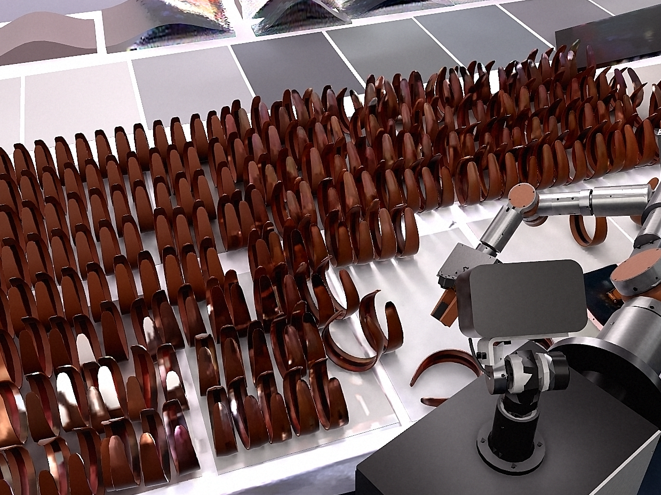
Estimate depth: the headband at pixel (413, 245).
~187 cm

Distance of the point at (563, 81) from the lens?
~252 cm

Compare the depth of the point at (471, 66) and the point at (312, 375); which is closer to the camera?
the point at (312, 375)

